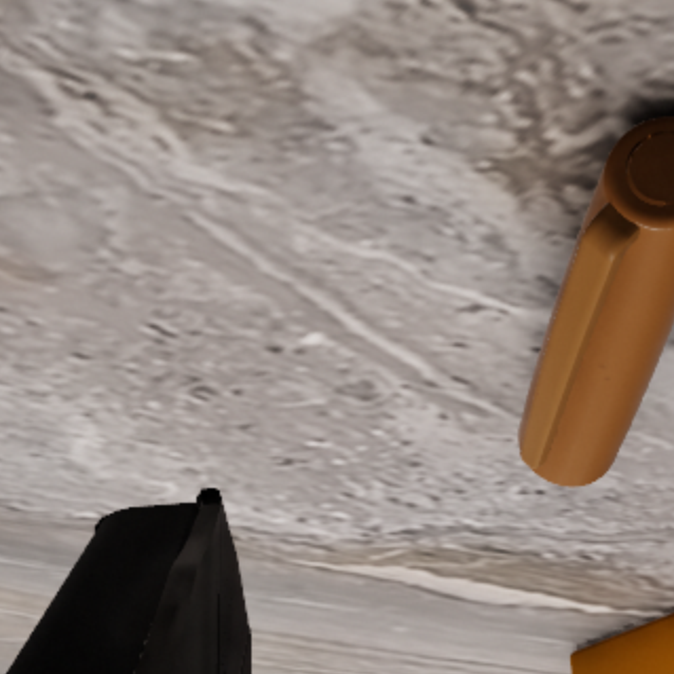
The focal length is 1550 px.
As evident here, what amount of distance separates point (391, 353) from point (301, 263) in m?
0.023

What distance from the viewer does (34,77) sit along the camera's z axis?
0.484 ft

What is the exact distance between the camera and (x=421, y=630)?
272mm

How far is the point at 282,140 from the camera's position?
156 mm

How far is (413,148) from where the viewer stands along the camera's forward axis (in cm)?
15.8

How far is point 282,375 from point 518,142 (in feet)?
0.174

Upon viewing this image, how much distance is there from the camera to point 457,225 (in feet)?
0.556

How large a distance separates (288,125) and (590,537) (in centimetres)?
11.0

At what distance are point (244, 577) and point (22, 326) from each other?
0.079 metres

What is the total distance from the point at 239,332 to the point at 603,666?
118 mm

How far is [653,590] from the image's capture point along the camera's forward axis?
0.850ft

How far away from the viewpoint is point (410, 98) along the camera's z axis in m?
0.151

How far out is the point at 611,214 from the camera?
15.0 centimetres

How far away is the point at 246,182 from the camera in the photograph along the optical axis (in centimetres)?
16.2

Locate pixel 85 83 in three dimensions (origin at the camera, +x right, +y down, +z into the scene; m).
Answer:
(-0.024, -0.024, 0.149)

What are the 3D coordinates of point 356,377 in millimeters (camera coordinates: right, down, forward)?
(2, 5, 197)

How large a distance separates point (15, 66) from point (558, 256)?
6.5 centimetres

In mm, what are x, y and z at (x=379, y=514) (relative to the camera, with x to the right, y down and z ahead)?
(6, 26, 232)
